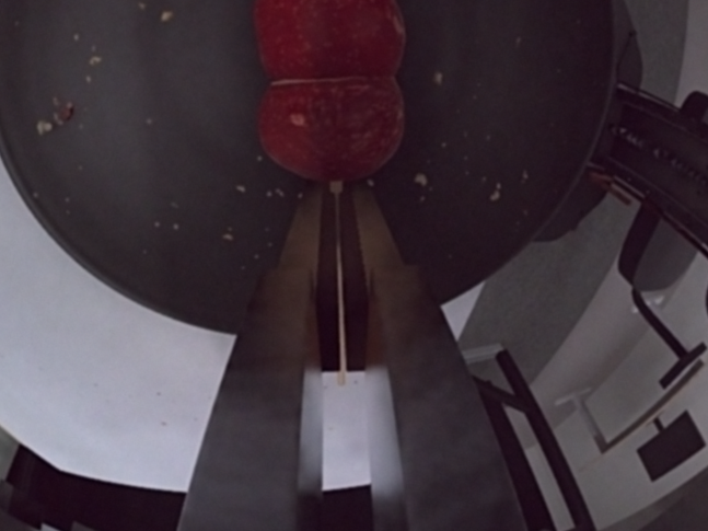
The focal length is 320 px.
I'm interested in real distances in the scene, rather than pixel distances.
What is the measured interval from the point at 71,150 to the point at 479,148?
13.2 cm

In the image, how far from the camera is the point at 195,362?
0.156 meters

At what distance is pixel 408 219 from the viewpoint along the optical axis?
0.365ft

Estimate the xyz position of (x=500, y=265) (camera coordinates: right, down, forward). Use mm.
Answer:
(59, 0, 120)

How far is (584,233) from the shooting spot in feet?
3.567

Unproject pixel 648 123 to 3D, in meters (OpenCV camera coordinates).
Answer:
(0.460, -0.213, 0.317)

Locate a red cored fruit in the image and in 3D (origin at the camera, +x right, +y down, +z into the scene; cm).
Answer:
(356, 134), at (0.1, -2.3, 5.3)

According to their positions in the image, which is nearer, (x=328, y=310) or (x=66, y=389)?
(x=328, y=310)

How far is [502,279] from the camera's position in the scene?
1.128 metres

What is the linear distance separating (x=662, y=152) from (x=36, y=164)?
592 mm

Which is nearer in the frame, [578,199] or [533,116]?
[533,116]

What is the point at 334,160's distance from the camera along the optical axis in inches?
2.17

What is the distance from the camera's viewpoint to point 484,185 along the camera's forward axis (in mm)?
107

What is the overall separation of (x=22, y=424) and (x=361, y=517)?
1325mm

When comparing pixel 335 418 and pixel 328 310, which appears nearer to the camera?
pixel 328 310

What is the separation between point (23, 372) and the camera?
138 mm

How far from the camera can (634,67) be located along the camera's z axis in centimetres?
36.2

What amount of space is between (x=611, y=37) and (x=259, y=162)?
131mm
